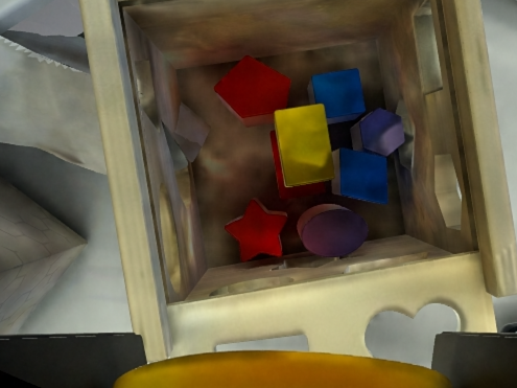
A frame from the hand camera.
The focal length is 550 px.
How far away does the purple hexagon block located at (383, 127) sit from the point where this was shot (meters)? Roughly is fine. around 0.29 meters
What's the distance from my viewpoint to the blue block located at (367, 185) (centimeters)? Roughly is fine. around 29 centimeters
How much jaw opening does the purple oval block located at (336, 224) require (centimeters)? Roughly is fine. around 4 centimeters
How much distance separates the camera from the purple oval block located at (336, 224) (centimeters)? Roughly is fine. around 27 centimeters
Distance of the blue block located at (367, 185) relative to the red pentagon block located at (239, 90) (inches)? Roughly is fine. around 3 inches
